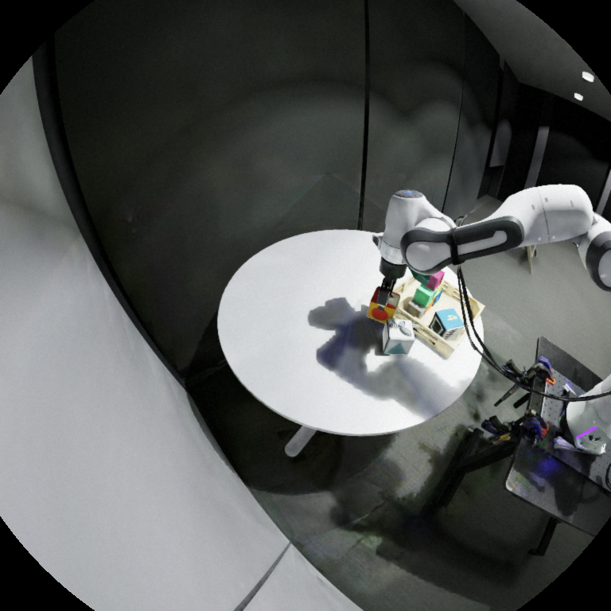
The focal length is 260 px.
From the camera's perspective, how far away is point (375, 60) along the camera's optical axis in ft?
2.980

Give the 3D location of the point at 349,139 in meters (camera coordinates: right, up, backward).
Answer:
(0.244, 0.916, -1.193)

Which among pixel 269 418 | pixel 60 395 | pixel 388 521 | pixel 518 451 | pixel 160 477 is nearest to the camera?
pixel 60 395

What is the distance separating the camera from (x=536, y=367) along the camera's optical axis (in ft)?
1.777

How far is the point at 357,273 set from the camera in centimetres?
101.1

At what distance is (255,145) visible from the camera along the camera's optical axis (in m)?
0.928

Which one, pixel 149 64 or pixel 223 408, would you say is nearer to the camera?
pixel 149 64

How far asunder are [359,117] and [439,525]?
86.38 inches

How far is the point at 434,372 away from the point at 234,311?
690 millimetres

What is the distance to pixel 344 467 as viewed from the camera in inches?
43.66

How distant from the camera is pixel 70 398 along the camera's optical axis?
228 mm

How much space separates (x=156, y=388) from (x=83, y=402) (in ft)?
1.719

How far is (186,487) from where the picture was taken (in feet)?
1.394

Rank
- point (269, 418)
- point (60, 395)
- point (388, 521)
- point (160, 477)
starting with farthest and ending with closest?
point (269, 418) → point (388, 521) → point (160, 477) → point (60, 395)

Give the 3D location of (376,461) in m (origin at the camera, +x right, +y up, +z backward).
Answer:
(0.368, -0.804, -1.119)

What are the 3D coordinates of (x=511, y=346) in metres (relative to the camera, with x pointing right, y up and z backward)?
(1.621, -0.323, -1.542)

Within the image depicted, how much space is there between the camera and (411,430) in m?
1.221

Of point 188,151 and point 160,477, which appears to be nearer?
point 160,477

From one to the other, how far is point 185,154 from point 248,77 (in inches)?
16.00

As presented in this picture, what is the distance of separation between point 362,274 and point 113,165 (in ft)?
3.425

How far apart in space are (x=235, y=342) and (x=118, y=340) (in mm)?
368

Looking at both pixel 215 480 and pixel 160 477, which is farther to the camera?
pixel 215 480

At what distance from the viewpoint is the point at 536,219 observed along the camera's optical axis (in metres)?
0.299
